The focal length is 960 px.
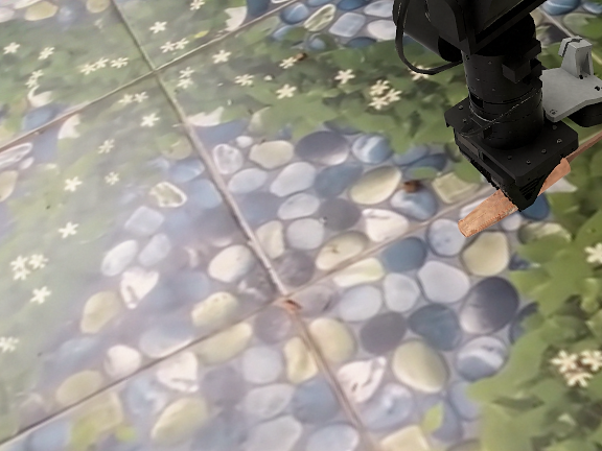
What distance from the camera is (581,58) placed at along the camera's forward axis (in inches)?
32.31

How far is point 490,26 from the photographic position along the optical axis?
69.9 centimetres

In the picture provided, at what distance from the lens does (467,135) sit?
0.761m

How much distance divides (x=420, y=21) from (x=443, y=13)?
0.092m

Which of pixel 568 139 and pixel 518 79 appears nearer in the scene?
pixel 518 79

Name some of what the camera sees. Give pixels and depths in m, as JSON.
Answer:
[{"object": "chisel", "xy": [480, 214], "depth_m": 0.857}]

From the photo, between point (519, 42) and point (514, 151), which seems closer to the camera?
point (519, 42)

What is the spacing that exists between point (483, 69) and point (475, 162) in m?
0.127

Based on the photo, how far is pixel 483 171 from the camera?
845 mm

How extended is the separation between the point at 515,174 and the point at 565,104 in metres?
0.077

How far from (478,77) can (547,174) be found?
14.7 cm

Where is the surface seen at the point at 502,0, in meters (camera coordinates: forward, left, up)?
(0.654, -0.137, 0.153)

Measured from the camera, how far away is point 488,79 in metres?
0.729

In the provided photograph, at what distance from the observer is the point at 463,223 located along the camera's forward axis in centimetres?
85.7

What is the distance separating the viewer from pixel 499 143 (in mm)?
784

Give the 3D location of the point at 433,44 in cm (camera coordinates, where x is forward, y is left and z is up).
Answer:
(76.4, -10.5, 14.4)

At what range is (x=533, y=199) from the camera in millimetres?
864

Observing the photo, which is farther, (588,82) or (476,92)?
(588,82)
